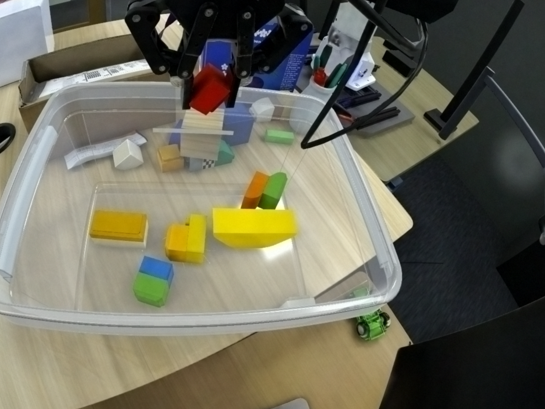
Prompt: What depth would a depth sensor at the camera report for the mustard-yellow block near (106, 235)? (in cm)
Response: approximately 28 cm

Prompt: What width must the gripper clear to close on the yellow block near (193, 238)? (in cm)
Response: approximately 4 cm

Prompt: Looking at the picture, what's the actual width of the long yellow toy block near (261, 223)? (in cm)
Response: approximately 5 cm

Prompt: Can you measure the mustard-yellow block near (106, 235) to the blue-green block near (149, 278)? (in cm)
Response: approximately 7 cm

